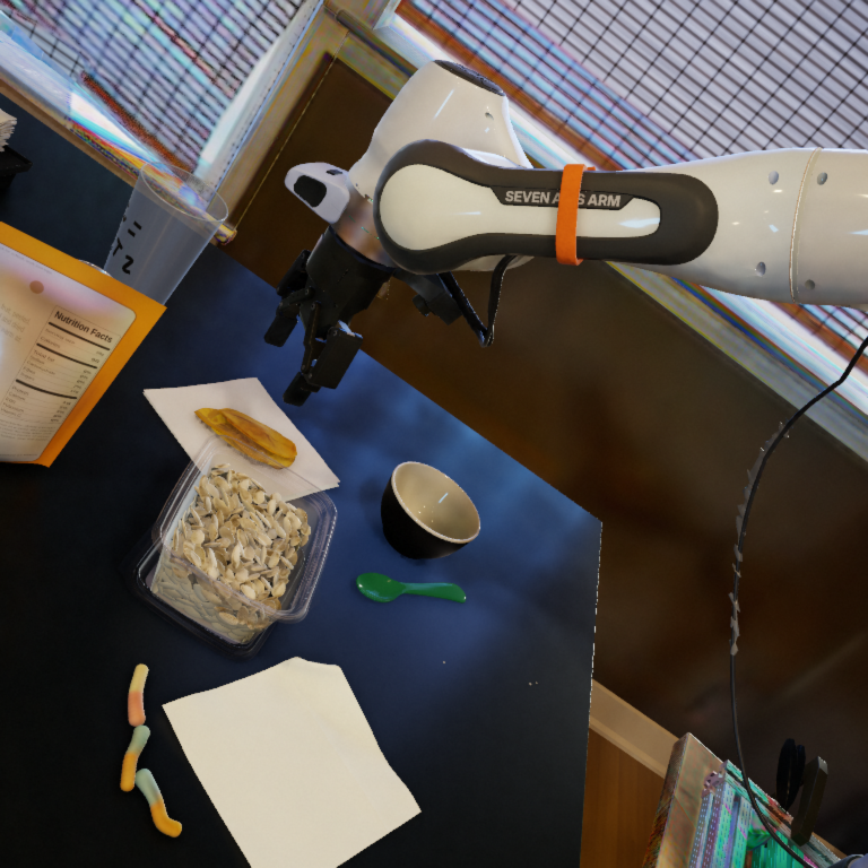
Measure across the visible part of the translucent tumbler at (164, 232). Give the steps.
Actual size: about 8.1 cm
Opposite edges: (125, 211), (200, 252)
Size in pixels = sqrt((200 - 125)^2 + (252 - 211)^2) = 85 px
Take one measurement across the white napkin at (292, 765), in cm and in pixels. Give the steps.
Actual size: about 16.2 cm
Opposite edges: (244, 678), (346, 860)
Size in pixels = sqrt((346 - 244)^2 + (860 - 678)^2) = 209 px
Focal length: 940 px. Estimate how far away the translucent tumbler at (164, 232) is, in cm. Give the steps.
Distance from the camera = focal length * actual size / size in pixels = 940 * 8.1 / 85 = 89.6 cm
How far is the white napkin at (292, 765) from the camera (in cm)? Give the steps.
Distance from the camera = focal length * actual size / size in pixels = 940 * 16.2 / 209 = 72.9 cm
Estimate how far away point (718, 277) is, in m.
0.666
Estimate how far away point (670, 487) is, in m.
1.976
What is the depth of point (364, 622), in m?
0.907
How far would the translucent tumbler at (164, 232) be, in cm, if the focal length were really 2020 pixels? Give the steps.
Distance from the camera = focal length * actual size / size in pixels = 2020 * 8.1 / 85 = 192.5 cm
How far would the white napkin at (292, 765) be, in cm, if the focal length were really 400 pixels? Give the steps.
Distance from the camera = focal length * actual size / size in pixels = 400 * 16.2 / 209 = 31.0 cm
